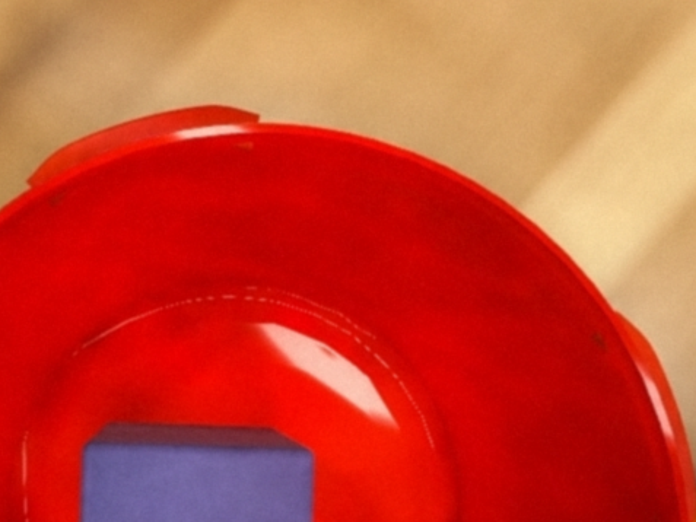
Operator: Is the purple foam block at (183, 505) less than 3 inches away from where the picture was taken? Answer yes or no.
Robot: No.
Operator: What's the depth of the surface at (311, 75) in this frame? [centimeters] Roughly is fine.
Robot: Roughly 29 centimeters.
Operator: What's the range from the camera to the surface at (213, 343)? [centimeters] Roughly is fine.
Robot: Roughly 28 centimeters.
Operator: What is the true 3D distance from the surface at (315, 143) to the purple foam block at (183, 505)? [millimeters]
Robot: Roughly 63 millimeters.
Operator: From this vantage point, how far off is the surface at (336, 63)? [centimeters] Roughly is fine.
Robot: Roughly 29 centimeters.
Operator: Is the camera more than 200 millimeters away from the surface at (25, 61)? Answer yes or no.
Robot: Yes.
